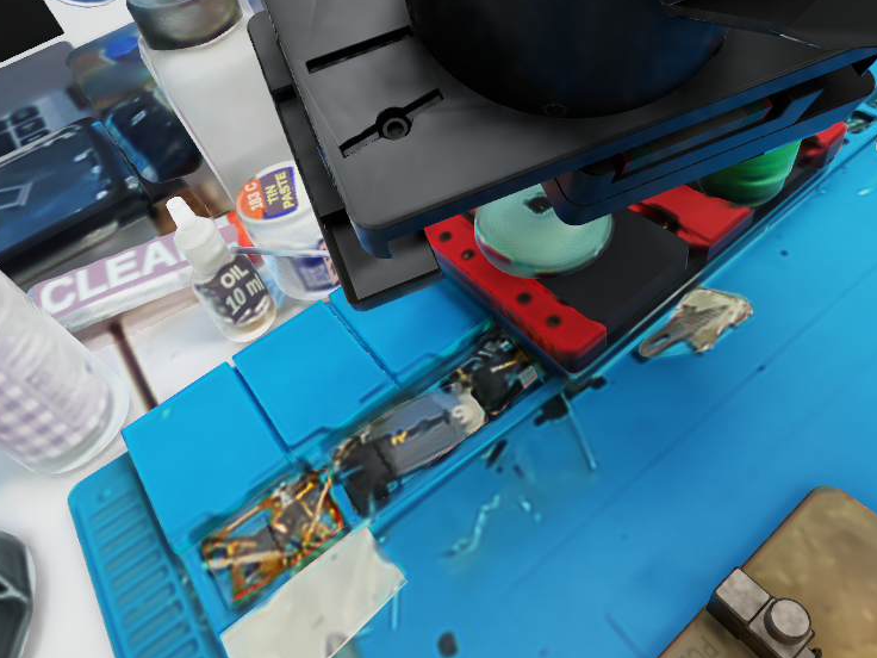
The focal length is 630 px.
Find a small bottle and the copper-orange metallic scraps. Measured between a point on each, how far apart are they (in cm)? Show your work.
Small bottle: pixel (237, 290), depth ≈ 21.8 cm
Copper-orange metallic scraps: pixel (286, 509), depth ≈ 18.0 cm
Gap across the image ≈ 7.0 cm
Depth gap = 21.8 − 18.0 = 3.8 cm
Distance = √(gap across the image² + depth gap²) = √(7.0² + 3.8²) = 8.0 cm
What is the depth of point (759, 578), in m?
0.148
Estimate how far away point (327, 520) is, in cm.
17.8
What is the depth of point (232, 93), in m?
0.250
